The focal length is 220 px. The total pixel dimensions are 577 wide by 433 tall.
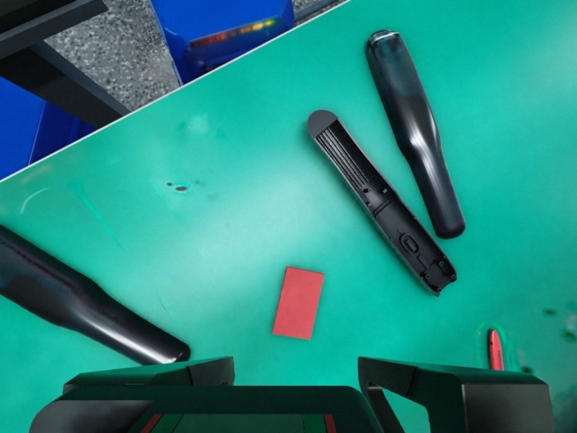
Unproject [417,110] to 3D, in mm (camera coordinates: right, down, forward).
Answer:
(130, -107, 224)

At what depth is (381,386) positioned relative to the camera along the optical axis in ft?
0.296

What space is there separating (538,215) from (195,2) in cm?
72.9

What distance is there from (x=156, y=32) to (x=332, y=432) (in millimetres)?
1506

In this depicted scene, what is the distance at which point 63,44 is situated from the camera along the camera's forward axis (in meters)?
1.009

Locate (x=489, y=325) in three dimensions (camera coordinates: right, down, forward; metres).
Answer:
(0.232, 0.125, 0.257)

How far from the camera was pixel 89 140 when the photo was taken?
0.203 metres

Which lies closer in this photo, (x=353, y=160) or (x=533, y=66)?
(x=353, y=160)

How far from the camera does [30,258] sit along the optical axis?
18.6 cm

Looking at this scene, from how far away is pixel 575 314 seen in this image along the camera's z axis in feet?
0.892

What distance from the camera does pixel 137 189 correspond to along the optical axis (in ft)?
0.684

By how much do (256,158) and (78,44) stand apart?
1.420 metres

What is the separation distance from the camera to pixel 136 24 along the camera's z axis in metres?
1.046

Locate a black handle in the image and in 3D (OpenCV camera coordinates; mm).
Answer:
(425,147), at (139, -69, 226)

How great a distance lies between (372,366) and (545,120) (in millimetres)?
364

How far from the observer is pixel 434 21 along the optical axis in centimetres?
24.6

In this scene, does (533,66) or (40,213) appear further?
(533,66)
